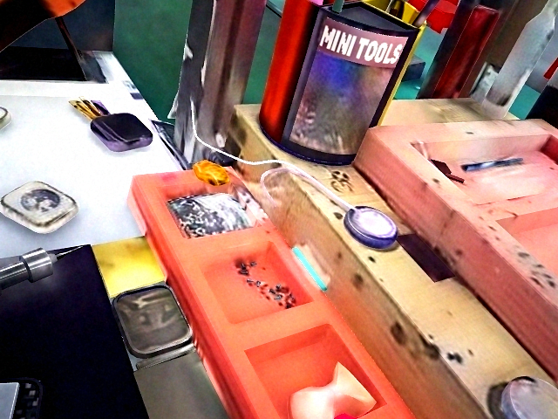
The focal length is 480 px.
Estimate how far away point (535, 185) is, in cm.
38.9
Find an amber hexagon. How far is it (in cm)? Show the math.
Location: (207, 175)
Endpoints: (192, 166), (229, 180)
Apparent size = √((229 − 192)² + (180 − 166)²) = 40 px
Actual size ≈ 3.2 cm
Distance from the camera = focal length × actual size / apparent size = 480 × 3.2 / 40 = 38.4 cm
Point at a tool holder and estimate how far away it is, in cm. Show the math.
Location: (318, 86)
Endpoints: (271, 61), (396, 90)
Apparent size = √((396 − 271)² + (90 − 61)²) = 128 px
Actual size ≈ 9.3 cm
Distance from the camera = focal length × actual size / apparent size = 480 × 9.3 / 128 = 34.9 cm
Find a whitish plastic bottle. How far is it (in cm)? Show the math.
Location: (522, 64)
Endpoints: (511, 50), (535, 65)
Apparent size = √((535 − 511)² + (65 − 50)²) = 28 px
Actual size ≈ 2.9 cm
Distance from the camera = focal length × actual size / apparent size = 480 × 2.9 / 28 = 49.7 cm
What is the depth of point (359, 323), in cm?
29.9
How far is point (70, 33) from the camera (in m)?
0.538
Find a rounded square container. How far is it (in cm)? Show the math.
Location: (138, 312)
Endpoints: (120, 332), (181, 308)
Apparent size = √((181 − 120)² + (332 − 308)²) = 66 px
Actual size ≈ 4.0 cm
Distance from the camera = focal length × actual size / apparent size = 480 × 4.0 / 66 = 29.1 cm
